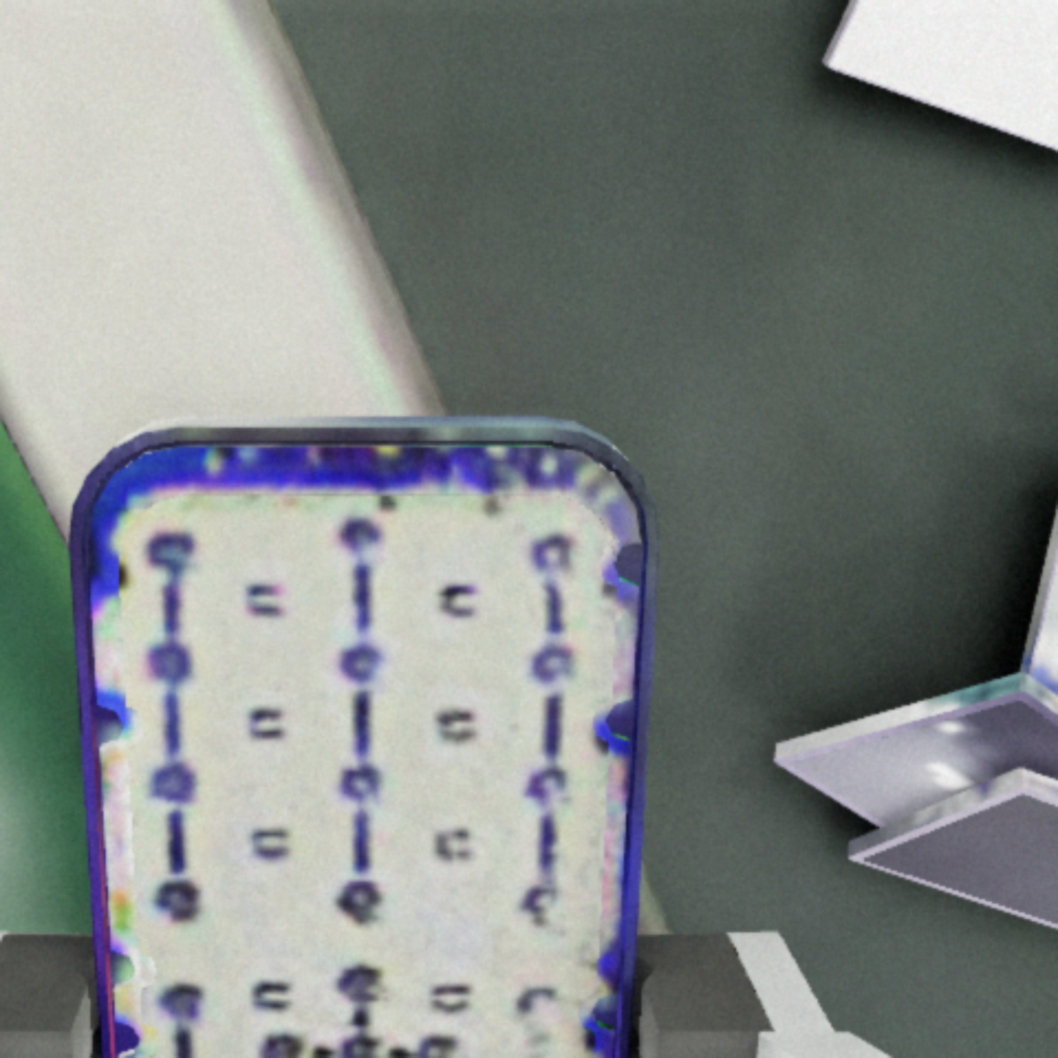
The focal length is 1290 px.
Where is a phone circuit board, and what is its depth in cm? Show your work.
Location: (448, 887)
Opposite edges: (81, 737), (648, 737)
Apparent span = 648 - 81 = 567 px
Real span ~ 4.9 cm
Distance from the camera = focal length * real span / apparent span = 1290 * 4.9 / 567 = 11.1 cm
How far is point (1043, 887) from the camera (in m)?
0.164
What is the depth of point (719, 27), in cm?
14.9
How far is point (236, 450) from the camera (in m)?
0.105
